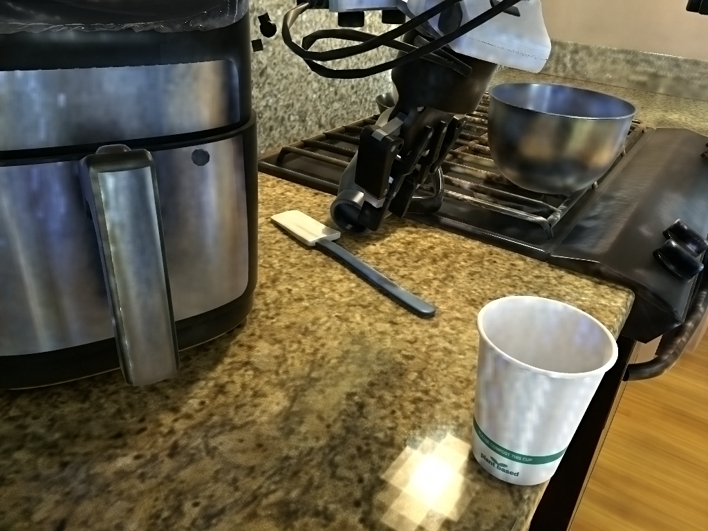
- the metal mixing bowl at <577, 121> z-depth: 0.722 meters
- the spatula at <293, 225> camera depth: 0.737 meters
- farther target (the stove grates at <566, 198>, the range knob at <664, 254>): the stove grates
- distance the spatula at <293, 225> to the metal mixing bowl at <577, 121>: 0.371 meters
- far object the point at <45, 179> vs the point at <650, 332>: the point at <650, 332>
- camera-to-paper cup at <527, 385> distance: 0.362 meters
